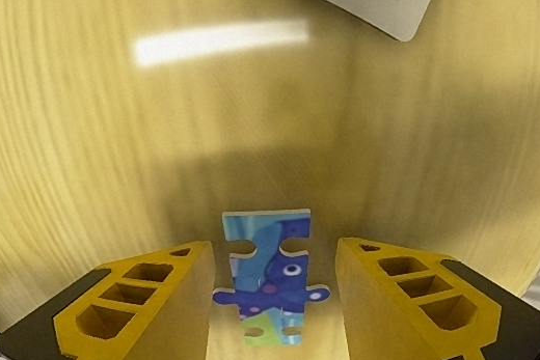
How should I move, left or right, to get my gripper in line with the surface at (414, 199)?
right
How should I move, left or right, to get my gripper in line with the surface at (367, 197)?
right
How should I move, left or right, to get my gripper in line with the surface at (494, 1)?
right
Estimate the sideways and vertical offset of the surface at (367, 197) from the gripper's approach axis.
3.0 cm right, 1.9 cm up
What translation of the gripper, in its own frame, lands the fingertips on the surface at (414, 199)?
4.8 cm right, 1.7 cm up, 0.5 cm forward
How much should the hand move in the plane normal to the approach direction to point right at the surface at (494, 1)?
6.8 cm right, 8.6 cm up
